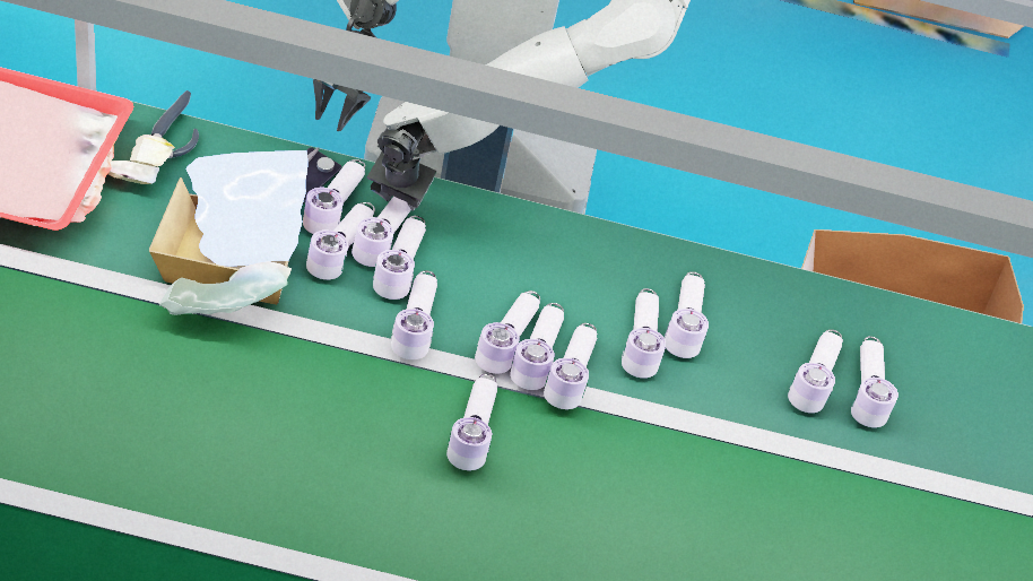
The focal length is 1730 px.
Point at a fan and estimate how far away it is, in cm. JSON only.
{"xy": [405, 249], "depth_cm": 298.8}
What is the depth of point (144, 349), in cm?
283.6
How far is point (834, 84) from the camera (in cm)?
454.0
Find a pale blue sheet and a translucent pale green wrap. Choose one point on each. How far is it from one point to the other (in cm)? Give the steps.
Pale blue sheet: at (265, 213), depth ≈ 298.8 cm
Translucent pale green wrap: at (257, 279), depth ≈ 284.9 cm
Offset across the image ≈ 12.7 cm
Depth offset = 298.8 − 284.9 = 13.9 cm
Distance = √(offset across the image² + depth offset²) = √(12.7² + 13.9²) = 18.8 cm
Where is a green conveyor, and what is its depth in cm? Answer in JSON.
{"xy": [229, 470], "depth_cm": 272.1}
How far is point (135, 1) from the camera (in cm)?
179.8
